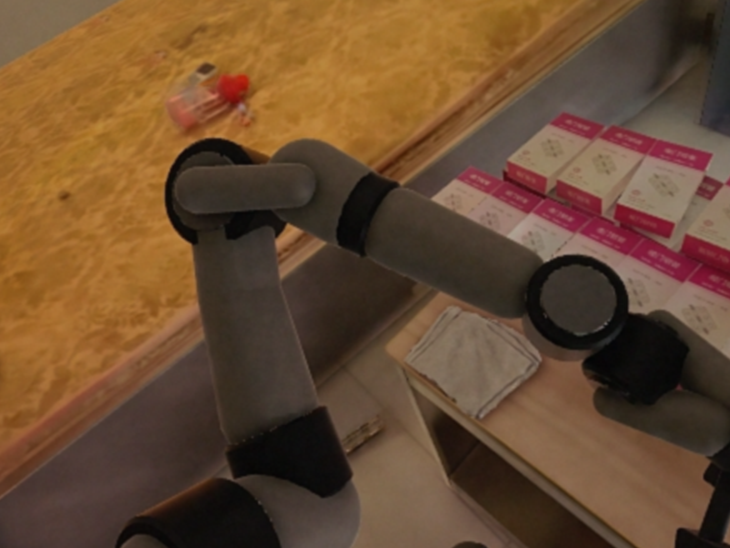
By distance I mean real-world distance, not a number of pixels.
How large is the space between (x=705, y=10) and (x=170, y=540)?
188.7 cm

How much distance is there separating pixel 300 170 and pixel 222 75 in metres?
1.10

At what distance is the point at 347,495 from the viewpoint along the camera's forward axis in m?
0.44

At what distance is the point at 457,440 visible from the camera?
1.02 m

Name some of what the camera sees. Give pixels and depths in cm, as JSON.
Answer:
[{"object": "grey cleaning cloth", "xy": [479, 367], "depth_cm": 69.3}]

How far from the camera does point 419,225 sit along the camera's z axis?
39.7 centimetres

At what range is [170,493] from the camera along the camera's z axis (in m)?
1.22

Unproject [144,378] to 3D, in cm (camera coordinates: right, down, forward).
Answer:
(-38.9, 18.5, 103.0)

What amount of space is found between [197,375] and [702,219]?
2.847 ft

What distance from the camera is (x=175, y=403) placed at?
42.99 inches

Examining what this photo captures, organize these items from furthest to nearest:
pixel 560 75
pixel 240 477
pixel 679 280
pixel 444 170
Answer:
pixel 560 75, pixel 444 170, pixel 679 280, pixel 240 477

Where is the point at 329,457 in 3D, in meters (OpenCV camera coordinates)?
(-0.027, 0.138, 0.437)

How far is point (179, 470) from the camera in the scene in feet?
3.92

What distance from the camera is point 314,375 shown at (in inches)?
51.76

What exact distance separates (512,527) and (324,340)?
20.87 inches

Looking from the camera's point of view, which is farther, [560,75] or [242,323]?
[560,75]

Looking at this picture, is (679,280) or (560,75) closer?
(679,280)

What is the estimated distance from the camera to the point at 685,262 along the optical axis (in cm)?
61.9
